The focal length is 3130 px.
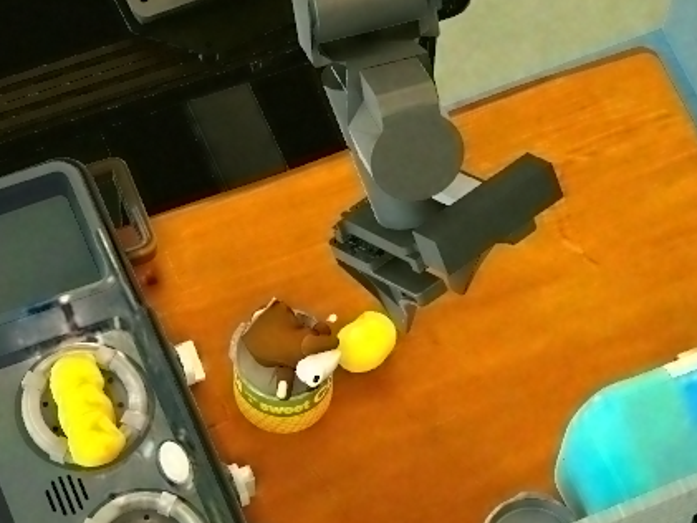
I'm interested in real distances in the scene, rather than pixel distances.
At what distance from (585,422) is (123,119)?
49.0 centimetres

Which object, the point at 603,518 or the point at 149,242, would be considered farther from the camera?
the point at 149,242

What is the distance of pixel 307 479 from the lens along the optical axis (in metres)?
2.092

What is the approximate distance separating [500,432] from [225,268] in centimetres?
22.3

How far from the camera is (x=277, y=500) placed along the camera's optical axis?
2.085 metres

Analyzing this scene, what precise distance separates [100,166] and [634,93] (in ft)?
1.267

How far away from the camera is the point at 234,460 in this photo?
6.881 ft

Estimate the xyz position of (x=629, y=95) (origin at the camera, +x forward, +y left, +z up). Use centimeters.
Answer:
(223.1, -20.0, 11.8)

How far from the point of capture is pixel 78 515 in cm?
203.3

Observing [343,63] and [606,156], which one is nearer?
[343,63]

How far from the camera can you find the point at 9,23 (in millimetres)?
2310

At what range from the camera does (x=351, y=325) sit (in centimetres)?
211.3

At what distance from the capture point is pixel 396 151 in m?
1.819

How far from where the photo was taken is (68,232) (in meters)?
2.157

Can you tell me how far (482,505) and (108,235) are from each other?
312 millimetres

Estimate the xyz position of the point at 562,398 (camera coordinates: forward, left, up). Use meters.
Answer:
(2.123, -0.145, -0.092)

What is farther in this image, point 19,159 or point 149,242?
point 19,159
